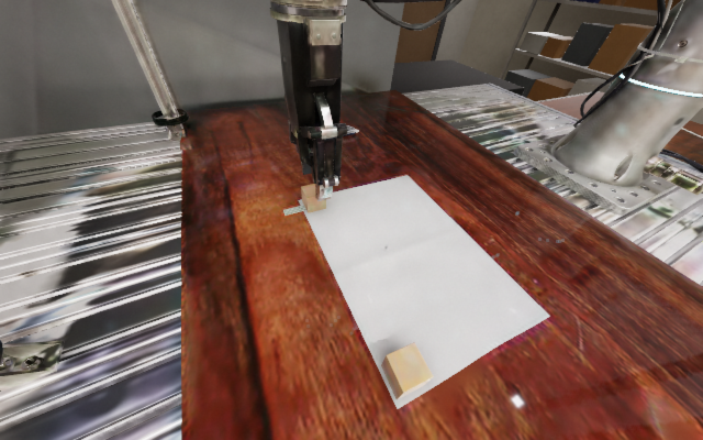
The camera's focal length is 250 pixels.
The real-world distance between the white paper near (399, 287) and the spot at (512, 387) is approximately 14 cm.
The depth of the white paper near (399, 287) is 30 cm.
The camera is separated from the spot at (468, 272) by 32 cm.
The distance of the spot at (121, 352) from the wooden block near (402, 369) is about 26 cm.
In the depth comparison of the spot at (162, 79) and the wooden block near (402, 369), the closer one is the wooden block near (402, 369).
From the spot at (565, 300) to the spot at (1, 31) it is 93 cm.
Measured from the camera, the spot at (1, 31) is 41 cm away.
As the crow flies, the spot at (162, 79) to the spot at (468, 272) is 61 cm.
